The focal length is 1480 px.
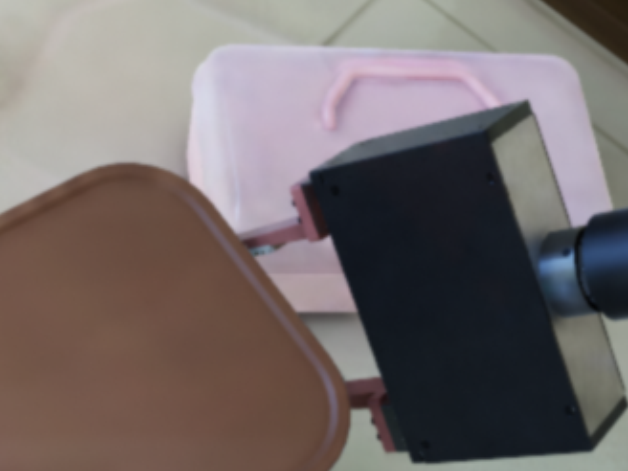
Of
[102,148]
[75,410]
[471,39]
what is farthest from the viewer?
[471,39]

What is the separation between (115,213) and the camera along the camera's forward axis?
2.167 ft

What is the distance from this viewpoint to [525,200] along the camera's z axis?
0.60 meters

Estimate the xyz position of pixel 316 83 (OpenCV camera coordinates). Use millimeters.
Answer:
(2, -93, 912)

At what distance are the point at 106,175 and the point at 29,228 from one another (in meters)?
0.04

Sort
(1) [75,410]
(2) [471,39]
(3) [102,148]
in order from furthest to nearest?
(2) [471,39] > (3) [102,148] > (1) [75,410]

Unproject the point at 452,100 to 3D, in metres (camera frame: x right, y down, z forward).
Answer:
(0.086, -0.084, 0.932)

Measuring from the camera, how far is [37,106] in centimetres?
99.2

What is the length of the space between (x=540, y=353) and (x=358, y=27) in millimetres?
532

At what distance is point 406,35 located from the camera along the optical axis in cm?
110.4

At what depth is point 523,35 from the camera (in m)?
1.13

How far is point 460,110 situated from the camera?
0.93m

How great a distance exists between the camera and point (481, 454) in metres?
0.64

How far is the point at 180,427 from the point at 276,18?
52.2 centimetres

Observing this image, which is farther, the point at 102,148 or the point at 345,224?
the point at 102,148

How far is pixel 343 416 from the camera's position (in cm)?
63.7

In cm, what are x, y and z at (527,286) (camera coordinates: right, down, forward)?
(8.5, 2.0, 59.9)

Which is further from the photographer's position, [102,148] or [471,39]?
[471,39]

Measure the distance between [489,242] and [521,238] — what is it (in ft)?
0.05

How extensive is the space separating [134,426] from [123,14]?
0.50m

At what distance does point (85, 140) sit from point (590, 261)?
0.49m

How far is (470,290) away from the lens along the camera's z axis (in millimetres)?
613

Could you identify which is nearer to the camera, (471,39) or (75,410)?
(75,410)
